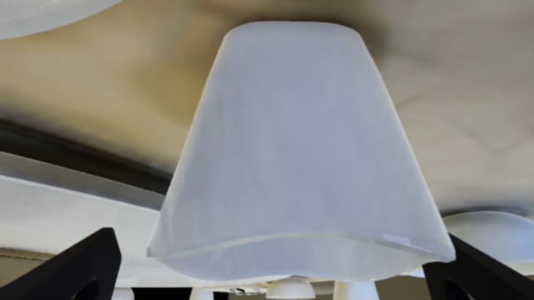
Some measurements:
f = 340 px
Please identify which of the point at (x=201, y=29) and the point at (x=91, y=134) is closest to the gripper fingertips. The point at (x=201, y=29)
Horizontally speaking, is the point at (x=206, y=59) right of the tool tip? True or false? False
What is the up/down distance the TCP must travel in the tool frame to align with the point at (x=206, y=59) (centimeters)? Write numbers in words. Up by five centimetres
